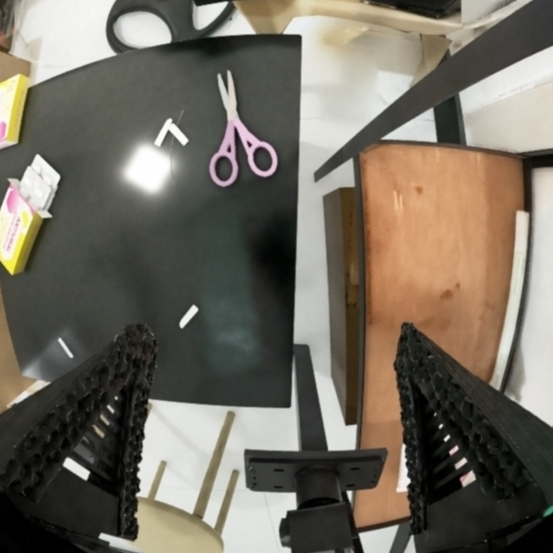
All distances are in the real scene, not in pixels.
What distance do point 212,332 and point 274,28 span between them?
0.502m

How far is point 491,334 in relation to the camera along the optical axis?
0.449 m

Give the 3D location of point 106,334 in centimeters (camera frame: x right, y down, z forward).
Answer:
(-22.4, 7.2, 34.3)

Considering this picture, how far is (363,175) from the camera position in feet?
1.283

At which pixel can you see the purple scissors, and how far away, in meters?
(231, 109), 0.283 meters

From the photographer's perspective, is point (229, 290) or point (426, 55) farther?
point (426, 55)

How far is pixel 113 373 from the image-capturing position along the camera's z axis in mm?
78

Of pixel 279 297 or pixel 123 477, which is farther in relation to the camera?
pixel 279 297

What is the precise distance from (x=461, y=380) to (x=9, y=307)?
550mm

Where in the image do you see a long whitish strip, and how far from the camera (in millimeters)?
(498, 379), 442 millimeters

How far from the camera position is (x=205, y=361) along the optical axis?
346 mm

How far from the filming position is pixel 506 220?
40.0 centimetres

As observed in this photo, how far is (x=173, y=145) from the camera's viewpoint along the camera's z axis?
0.297m

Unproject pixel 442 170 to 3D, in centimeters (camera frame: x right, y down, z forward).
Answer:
(24.9, -16.6, 38.6)

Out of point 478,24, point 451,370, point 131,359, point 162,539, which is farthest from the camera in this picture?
point 162,539

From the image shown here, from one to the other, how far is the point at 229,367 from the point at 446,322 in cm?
35.8

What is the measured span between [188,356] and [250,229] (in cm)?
17.0

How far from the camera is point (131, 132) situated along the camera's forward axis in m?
0.294

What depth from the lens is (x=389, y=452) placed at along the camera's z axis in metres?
0.510
